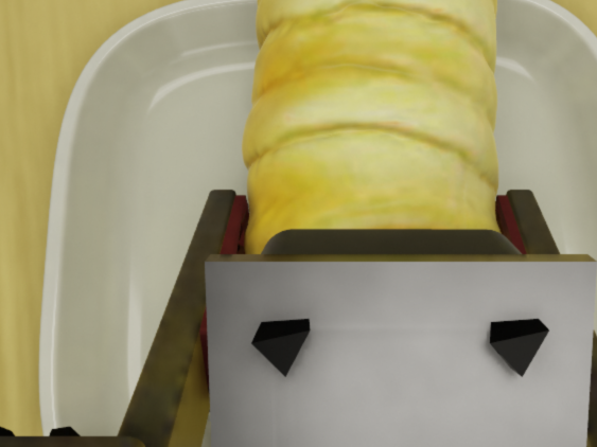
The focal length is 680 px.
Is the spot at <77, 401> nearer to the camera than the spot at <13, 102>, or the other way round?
The spot at <77, 401>
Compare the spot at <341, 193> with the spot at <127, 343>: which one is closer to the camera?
The spot at <341, 193>
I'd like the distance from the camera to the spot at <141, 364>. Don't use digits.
One hundred seventy-two millimetres
